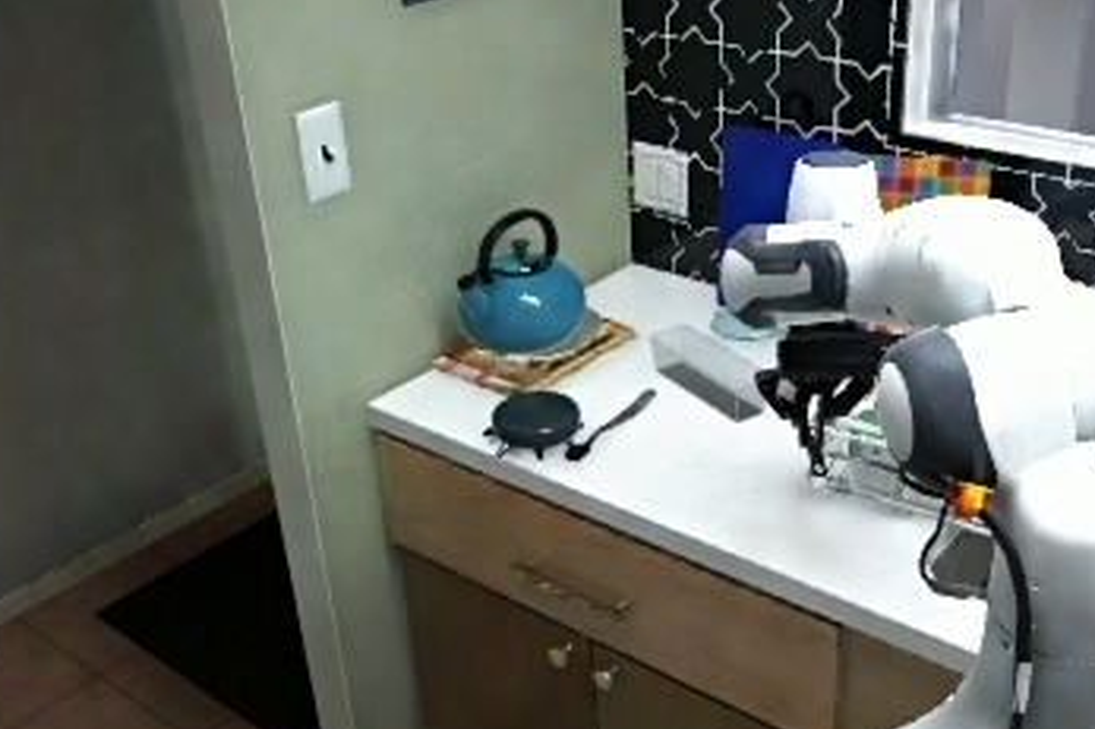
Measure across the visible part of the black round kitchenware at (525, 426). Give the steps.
True size ~ 12.5 cm
Opposite edges: (493, 426), (583, 426)
Size in pixels = 583 - 493 = 90 px
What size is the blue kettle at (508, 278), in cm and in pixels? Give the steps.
True size ~ 20.2 cm
Opposite edges: (486, 231), (543, 352)
Size in pixels = sqrt((543 - 486)**2 + (352 - 231)**2) = 134 px
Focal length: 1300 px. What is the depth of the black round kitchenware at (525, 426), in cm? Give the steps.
Depth = focal length * true size / size in pixels = 1300 * 12.5 / 90 = 180.6 cm
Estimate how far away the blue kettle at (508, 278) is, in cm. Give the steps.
Depth = focal length * true size / size in pixels = 1300 * 20.2 / 134 = 196.0 cm
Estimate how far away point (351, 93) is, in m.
1.77
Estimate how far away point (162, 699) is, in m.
2.74
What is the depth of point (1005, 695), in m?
0.88
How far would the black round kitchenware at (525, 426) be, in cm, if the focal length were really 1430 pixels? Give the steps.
Depth = focal length * true size / size in pixels = 1430 * 12.5 / 90 = 198.6 cm
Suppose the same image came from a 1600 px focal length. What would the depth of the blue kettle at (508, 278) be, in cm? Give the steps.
Depth = focal length * true size / size in pixels = 1600 * 20.2 / 134 = 241.2 cm
